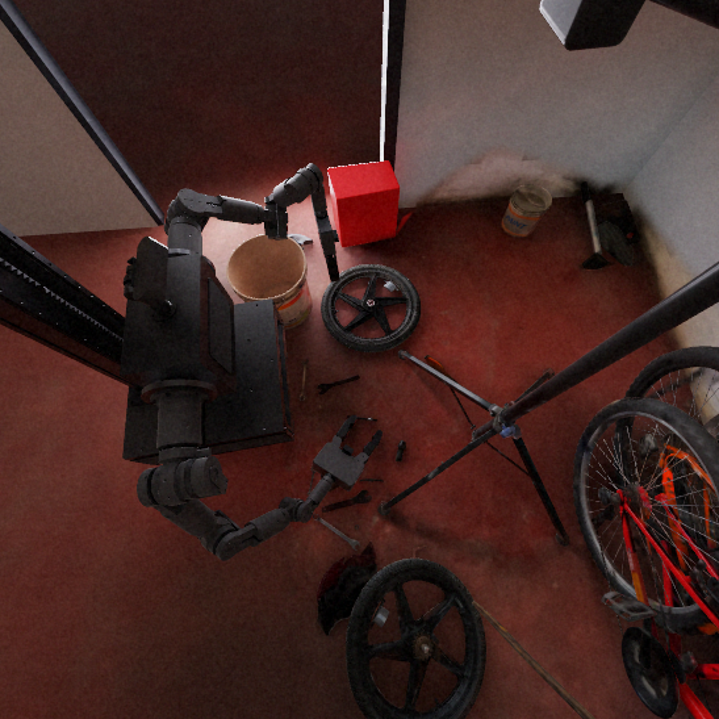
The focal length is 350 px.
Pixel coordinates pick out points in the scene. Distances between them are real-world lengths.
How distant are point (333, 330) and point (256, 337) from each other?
46.4 cm

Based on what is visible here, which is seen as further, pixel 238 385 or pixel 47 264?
pixel 238 385

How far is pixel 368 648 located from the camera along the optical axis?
3.690 ft

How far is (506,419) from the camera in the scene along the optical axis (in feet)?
3.63

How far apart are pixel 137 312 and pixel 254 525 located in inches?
26.49

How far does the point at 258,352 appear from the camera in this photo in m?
1.25

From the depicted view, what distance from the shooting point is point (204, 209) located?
1078 millimetres

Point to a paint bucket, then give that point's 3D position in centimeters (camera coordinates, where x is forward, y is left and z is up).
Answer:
(515, 218), at (182.2, -82.7, 73.7)

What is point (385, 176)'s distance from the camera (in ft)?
5.45

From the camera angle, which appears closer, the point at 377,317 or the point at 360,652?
the point at 360,652

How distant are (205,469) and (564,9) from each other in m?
0.89

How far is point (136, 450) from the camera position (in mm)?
1132

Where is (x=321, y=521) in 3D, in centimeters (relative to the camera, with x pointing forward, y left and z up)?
(138.9, 15.0, -64.8)

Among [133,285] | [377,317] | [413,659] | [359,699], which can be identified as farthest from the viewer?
[377,317]

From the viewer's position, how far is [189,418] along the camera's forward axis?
0.83m

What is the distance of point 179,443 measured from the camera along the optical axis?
812 mm

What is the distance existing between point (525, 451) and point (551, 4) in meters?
1.15

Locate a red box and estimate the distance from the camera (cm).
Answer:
(364, 187), 163.9 cm

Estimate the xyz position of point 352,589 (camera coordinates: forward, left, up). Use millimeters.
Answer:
(1230, 21, -819)
